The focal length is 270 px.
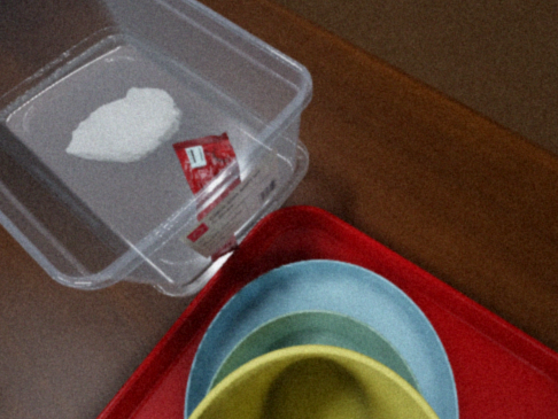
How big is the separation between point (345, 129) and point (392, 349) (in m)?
0.229

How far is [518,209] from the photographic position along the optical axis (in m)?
0.232

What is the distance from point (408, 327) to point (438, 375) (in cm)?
3.8

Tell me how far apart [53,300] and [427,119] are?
0.399m

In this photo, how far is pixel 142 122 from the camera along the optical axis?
29.5cm

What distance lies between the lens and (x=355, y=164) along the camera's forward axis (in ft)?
0.909

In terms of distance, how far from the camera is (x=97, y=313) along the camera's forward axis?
24.9 cm

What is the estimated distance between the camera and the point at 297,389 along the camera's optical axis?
0.135 meters

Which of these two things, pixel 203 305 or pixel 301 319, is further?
pixel 203 305

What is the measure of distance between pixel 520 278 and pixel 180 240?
275 mm

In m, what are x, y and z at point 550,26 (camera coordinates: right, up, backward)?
(0.219, 0.143, -0.200)

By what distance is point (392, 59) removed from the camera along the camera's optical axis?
32.5cm

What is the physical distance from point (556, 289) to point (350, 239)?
183mm

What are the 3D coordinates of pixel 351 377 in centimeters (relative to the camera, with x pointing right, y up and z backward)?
(4.0, -8.8, -13.0)

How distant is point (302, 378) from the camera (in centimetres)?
13.6

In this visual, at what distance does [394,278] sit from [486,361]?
0.302 ft

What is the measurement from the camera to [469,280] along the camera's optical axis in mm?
212

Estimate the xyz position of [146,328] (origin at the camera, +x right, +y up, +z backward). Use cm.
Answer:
(-10.4, -10.3, -23.7)

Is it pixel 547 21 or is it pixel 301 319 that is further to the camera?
pixel 547 21

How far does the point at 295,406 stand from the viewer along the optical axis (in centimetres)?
13.2
